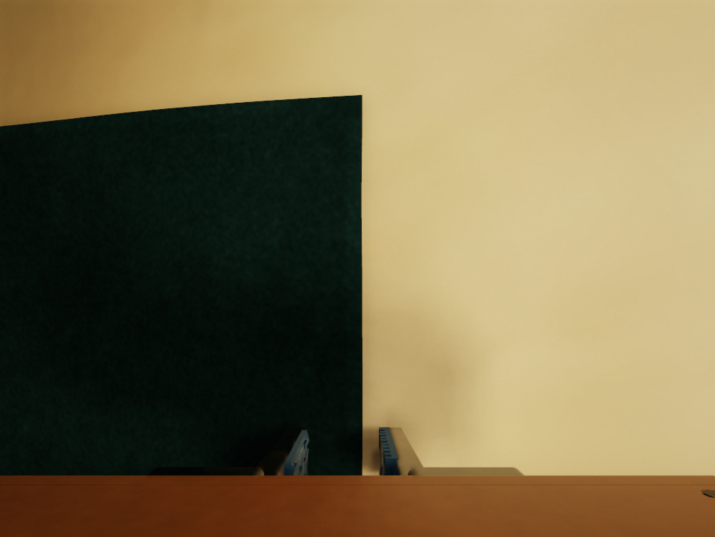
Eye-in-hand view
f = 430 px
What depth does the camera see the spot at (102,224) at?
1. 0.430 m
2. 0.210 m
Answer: 2
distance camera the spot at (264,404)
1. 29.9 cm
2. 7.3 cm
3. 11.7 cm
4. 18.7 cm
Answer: 4
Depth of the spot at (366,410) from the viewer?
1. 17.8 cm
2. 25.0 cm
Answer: 1
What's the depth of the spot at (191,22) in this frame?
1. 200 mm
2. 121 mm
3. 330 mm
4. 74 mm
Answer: 1
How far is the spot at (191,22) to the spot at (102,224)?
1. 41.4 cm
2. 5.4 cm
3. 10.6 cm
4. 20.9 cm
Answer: 3
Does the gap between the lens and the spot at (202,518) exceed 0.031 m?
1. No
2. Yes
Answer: 2
